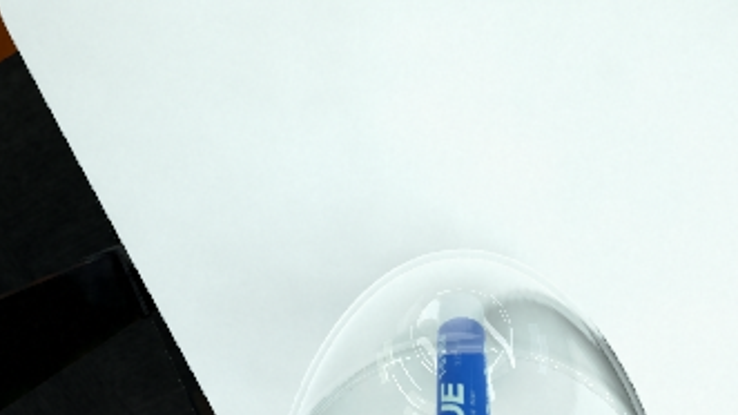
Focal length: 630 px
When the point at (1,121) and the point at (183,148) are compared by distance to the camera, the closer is the point at (183,148).
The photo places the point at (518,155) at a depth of 22 cm.
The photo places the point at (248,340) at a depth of 24 cm.
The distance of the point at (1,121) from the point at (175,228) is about 80 cm.
